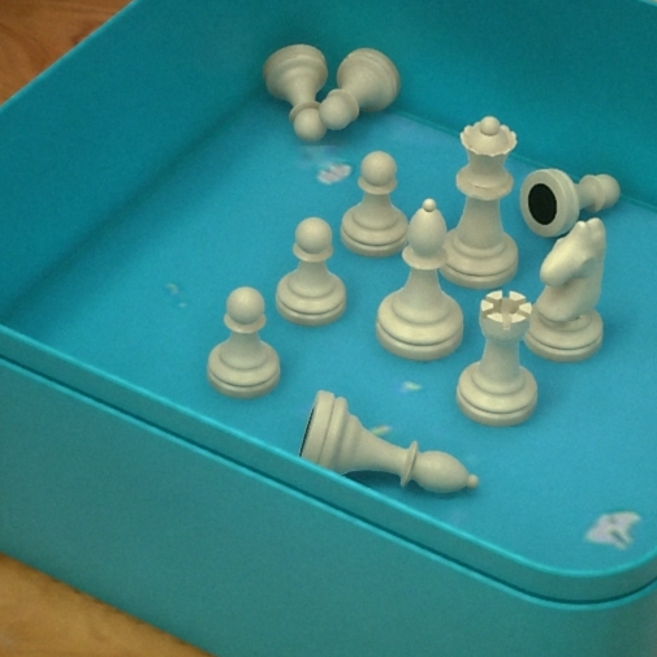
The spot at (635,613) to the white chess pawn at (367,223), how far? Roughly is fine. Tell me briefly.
Looks like 17 cm.
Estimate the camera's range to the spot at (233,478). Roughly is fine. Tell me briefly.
It's roughly 50 cm from the lens.
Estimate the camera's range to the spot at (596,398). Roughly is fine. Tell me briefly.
It's roughly 60 cm from the lens.
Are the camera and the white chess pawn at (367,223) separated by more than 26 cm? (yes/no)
yes
